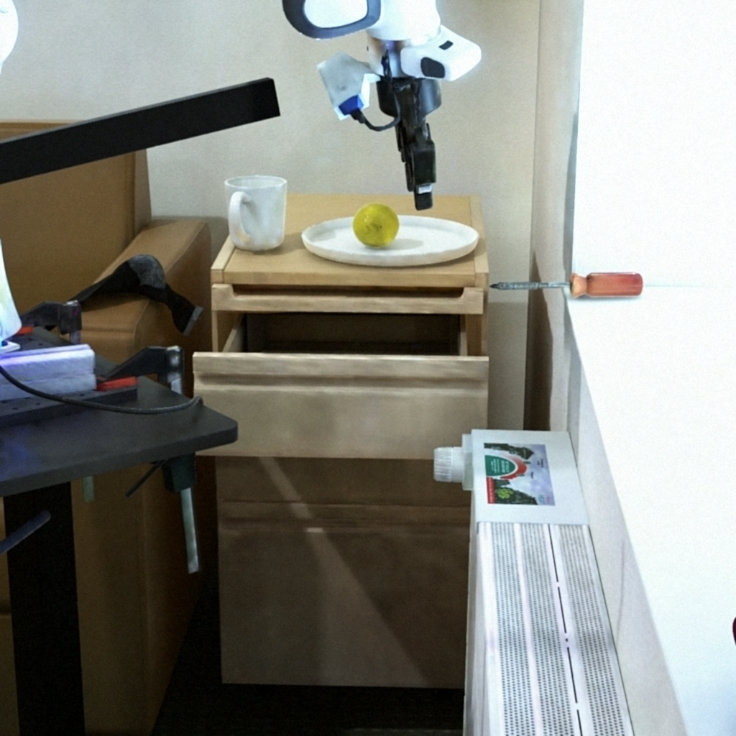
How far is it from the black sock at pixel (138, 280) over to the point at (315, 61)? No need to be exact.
roughly 3 feet
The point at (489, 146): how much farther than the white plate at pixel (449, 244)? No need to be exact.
roughly 2 feet
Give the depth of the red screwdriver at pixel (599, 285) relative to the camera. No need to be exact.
roughly 7 feet
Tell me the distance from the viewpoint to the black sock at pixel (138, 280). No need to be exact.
roughly 8 feet
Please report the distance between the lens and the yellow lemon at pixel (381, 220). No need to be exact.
roughly 8 feet
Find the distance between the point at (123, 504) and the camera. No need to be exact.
roughly 7 feet
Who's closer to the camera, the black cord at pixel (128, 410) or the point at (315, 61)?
the black cord at pixel (128, 410)
